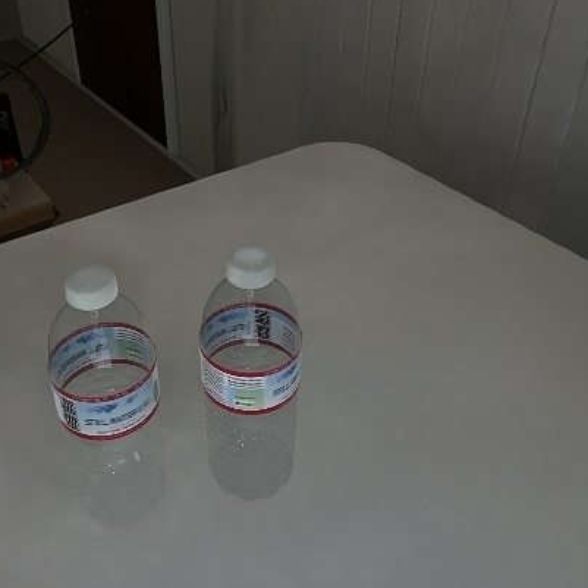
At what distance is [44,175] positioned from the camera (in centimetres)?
233.5

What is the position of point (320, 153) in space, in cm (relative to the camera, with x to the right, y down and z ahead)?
(3.6, -19.5, 90.8)

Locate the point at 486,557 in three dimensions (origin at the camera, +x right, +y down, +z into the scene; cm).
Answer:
(12.5, 17.3, 45.8)

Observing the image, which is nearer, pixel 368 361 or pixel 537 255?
pixel 368 361

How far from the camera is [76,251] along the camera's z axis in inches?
27.87

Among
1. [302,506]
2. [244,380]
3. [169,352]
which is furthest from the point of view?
[169,352]

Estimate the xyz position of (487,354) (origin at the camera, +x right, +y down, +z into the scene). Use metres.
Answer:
(0.171, 0.053, 0.610)

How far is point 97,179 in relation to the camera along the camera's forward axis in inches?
91.38

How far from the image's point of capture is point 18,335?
1.974 ft

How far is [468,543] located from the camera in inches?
18.32

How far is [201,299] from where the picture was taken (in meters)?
0.65

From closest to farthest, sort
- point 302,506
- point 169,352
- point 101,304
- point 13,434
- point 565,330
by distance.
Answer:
point 101,304 → point 302,506 → point 13,434 → point 169,352 → point 565,330

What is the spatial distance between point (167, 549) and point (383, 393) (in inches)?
8.52

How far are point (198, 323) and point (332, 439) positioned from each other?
0.579 feet

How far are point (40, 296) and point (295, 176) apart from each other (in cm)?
36.5

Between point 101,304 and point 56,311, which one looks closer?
point 101,304

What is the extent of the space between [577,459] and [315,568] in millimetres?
220

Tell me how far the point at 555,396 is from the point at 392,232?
10.36 inches

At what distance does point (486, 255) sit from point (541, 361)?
160mm

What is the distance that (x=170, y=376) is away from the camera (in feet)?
1.87

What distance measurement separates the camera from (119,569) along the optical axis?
1.429 ft

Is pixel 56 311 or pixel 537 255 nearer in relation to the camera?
pixel 56 311

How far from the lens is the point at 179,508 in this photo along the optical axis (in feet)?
1.55
